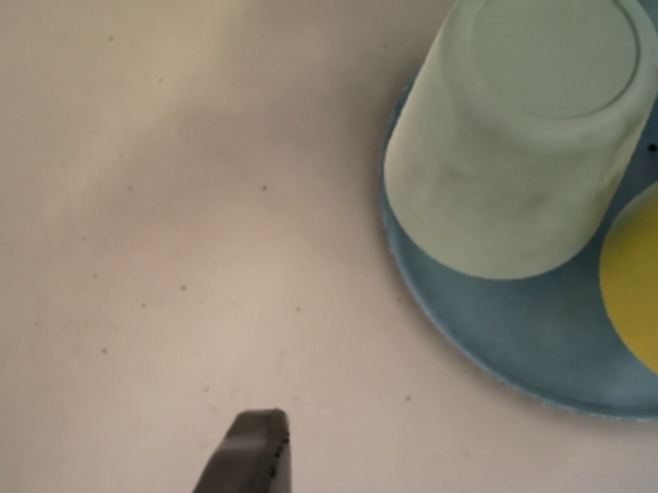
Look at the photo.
> How far does the surface at <271, 315> lie from the point of view of this shot?
About 33.9 centimetres from the camera.
> Quick sanity check: the surface at <96, 379> more than 50 centimetres out from the camera?
no
> is the surface at <98, 433> closer than 10 centimetres to the camera
no
> Straight-line distance, the surface at <480, 423> to the surface at <96, 379>?
Roughly 14.6 centimetres.
> I want the one farther from the camera, the surface at <621, 124> or the surface at <480, 423>.
Farther: the surface at <480, 423>
